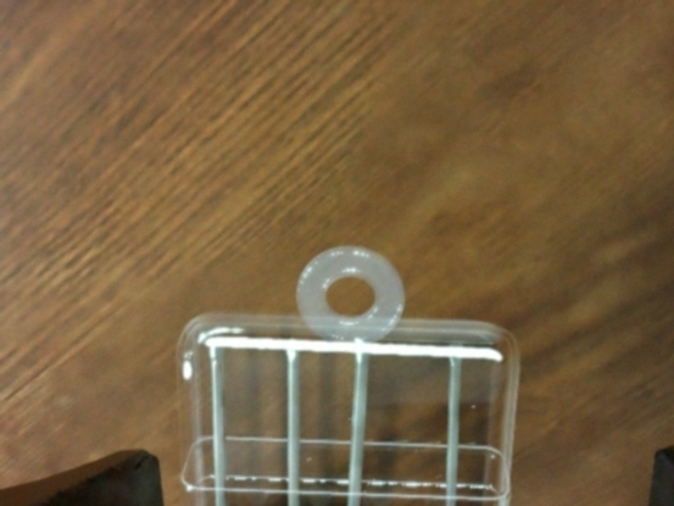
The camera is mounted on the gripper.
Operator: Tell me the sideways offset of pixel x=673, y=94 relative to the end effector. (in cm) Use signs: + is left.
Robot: -5.1
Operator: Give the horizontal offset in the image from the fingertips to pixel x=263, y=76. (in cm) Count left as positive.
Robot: 2.7
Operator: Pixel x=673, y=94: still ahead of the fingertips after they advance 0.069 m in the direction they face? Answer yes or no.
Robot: No.
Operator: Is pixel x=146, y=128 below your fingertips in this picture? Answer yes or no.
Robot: No.
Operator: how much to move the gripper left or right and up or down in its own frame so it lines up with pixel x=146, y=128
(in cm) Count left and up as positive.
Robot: 5.1, 6.0
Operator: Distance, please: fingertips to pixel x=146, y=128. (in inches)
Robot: 3.3
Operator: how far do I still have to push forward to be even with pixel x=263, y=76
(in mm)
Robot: 28
